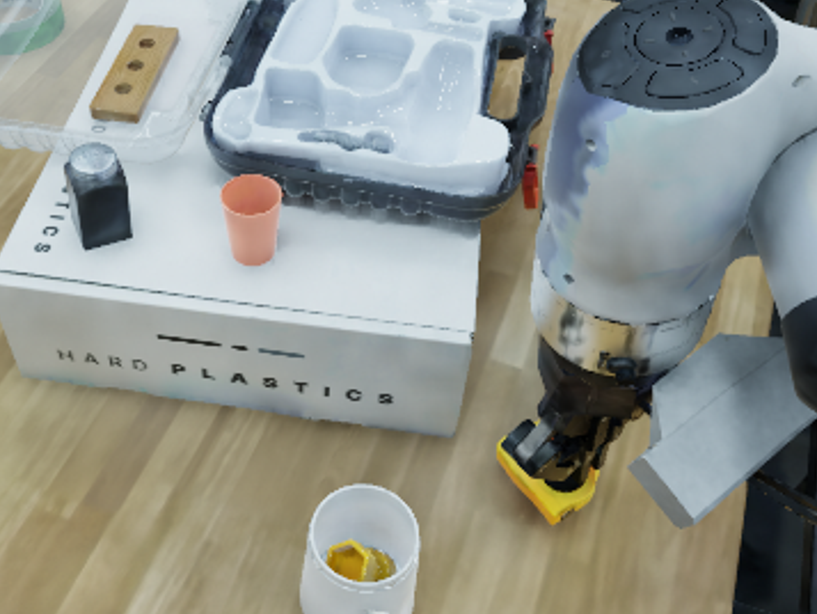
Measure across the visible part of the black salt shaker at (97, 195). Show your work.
True size ≈ 7.3 cm
Edge pixels: (89, 142), (106, 244)
Size in the image = √((106 − 89)² + (244 − 142)²) = 103 px
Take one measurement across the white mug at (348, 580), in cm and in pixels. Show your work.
True size ≈ 6.7 cm
Edge pixels: (302, 573), (414, 590)
Size in the image = √((414 − 302)² + (590 − 573)²) = 113 px
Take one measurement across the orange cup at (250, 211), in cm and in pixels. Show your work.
True size ≈ 6.1 cm
Edge pixels: (250, 174), (250, 265)
Size in the image = 265 − 174 = 91 px
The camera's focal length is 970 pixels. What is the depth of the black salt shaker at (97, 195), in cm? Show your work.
Distance from the camera = focal length × true size / size in the image = 970 × 7.3 / 103 = 68.7 cm
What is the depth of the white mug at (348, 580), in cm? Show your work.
Distance from the camera = focal length × true size / size in the image = 970 × 6.7 / 113 = 57.5 cm
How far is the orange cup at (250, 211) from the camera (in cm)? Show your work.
Distance from the camera = focal length × true size / size in the image = 970 × 6.1 / 91 = 65.0 cm
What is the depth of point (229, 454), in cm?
69.3
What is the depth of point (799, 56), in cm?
36.1
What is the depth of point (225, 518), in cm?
65.9
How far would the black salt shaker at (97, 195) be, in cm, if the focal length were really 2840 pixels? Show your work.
Distance from the camera = focal length × true size / size in the image = 2840 × 7.3 / 103 = 201.3 cm
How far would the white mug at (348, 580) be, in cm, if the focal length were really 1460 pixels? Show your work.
Distance from the camera = focal length × true size / size in the image = 1460 × 6.7 / 113 = 86.6 cm
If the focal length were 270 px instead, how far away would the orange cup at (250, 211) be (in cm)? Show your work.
Distance from the camera = focal length × true size / size in the image = 270 × 6.1 / 91 = 18.1 cm
